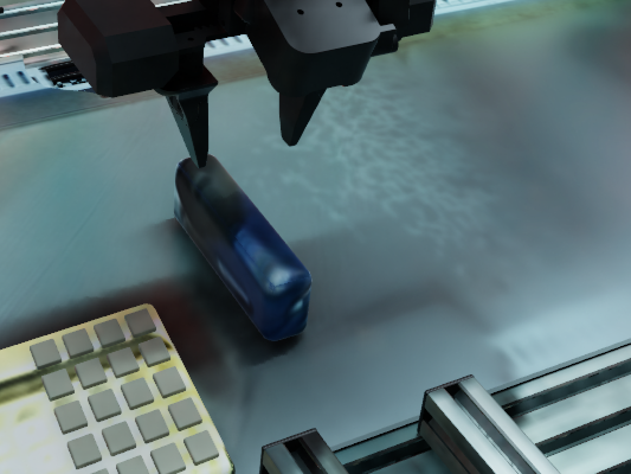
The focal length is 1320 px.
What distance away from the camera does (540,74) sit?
0.980 m

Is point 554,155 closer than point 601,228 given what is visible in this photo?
No

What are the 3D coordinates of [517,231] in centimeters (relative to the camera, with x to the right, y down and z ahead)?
(12.6, -0.3, 82.2)

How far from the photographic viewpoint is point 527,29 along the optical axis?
3.394 ft

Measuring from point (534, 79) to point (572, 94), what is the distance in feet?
0.100

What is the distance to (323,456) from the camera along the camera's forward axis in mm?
623

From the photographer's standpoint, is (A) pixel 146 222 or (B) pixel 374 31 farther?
(A) pixel 146 222

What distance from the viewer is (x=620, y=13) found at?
1.070 meters

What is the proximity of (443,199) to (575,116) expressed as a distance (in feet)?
0.502

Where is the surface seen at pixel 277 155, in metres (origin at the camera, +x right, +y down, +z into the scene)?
(-0.025, -0.053, 0.865)

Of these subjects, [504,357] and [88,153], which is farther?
[88,153]

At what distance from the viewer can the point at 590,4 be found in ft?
3.537

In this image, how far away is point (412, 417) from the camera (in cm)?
68.6

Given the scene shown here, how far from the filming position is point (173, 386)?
661 mm

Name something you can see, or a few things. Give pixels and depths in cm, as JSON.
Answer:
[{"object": "blue stapler", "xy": [281, 281], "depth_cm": 69.4}]

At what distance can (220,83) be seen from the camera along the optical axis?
0.929 meters

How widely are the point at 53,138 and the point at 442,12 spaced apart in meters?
0.348

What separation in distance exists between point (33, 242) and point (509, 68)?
397mm
